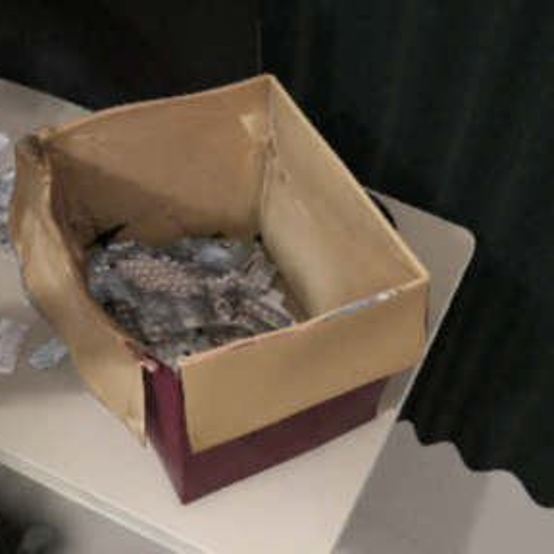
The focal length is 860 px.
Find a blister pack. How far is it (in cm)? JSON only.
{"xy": [135, 297], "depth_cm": 108.7}
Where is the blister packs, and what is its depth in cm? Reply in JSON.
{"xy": [224, 277], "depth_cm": 121.5}
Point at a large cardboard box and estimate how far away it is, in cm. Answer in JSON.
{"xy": [218, 433], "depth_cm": 87.3}
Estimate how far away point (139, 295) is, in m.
1.092
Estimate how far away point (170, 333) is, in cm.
106.9
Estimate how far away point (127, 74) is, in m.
1.264
